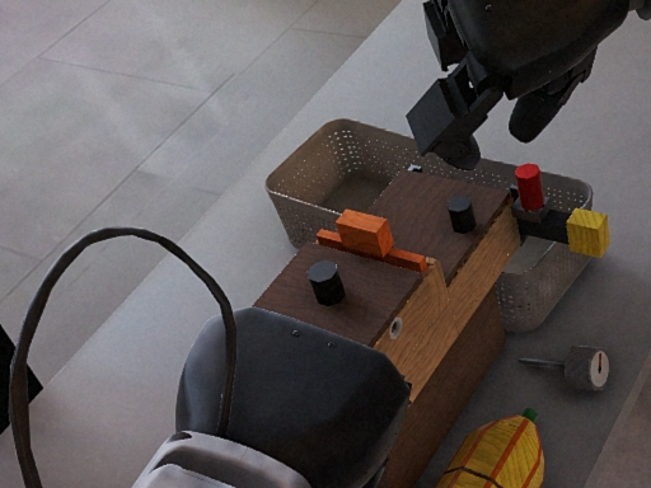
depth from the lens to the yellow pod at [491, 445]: 55.2 centimetres
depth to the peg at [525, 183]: 59.0 centimetres
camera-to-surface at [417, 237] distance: 59.7 centimetres
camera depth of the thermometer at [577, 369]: 60.3 centimetres
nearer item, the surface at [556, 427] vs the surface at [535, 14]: the surface at [535, 14]
